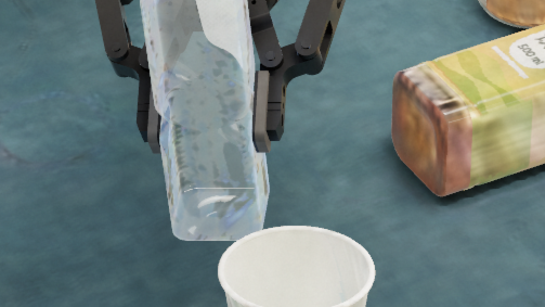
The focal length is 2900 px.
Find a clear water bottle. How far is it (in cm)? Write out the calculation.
Pixel: (193, 85)
Edges: (154, 101), (253, 89)
Size in pixels = √((253 - 154)² + (101 - 89)²) = 100 px
Real size ≈ 5.1 cm
Distance = focal length × real size / size in pixels = 2900 × 5.1 / 100 = 147.9 cm
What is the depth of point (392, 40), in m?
1.715
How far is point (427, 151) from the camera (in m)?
1.587
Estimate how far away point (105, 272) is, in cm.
153.4
